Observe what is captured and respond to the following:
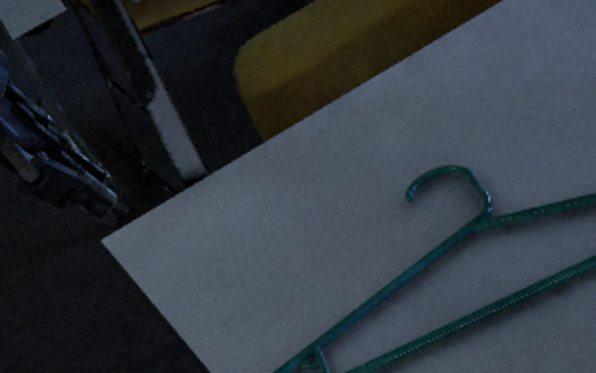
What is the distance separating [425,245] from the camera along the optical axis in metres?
1.211

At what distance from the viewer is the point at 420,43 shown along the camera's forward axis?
175.0 cm

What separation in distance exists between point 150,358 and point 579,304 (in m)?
1.714

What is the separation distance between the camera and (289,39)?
1694 millimetres

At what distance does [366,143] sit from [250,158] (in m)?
0.129

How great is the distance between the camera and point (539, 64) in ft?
4.573

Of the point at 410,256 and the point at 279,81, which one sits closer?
the point at 410,256

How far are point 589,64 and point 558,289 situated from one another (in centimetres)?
33.1

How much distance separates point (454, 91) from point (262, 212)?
8.46 inches

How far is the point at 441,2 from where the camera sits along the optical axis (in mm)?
1747

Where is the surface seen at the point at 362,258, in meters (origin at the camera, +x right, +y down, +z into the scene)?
(0.052, 0.058, 1.232)

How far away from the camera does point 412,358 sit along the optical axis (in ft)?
3.572

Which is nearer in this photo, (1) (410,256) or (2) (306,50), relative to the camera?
(1) (410,256)

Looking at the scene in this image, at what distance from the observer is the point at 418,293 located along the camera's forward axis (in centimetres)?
115.7

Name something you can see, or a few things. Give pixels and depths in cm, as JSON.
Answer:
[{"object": "green coat hanger", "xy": [521, 295], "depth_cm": 108.6}]

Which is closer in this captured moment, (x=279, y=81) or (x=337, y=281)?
(x=337, y=281)

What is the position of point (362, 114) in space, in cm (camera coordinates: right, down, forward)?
(6.1, -6.8, 145.3)

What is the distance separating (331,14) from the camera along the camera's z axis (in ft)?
5.624
